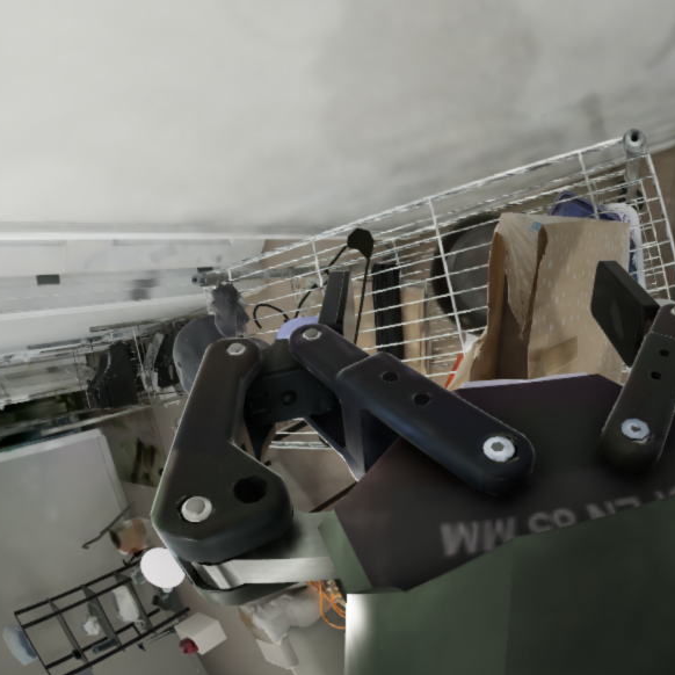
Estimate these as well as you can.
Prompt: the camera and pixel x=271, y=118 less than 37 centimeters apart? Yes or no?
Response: no

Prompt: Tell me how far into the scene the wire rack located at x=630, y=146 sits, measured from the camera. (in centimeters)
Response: 47.4 centimeters

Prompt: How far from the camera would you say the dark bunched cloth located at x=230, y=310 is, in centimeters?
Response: 92.6 centimeters

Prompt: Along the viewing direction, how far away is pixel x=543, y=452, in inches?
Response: 3.0 inches

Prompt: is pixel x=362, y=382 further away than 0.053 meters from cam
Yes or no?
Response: yes

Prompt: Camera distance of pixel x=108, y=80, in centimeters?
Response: 36.6 centimeters

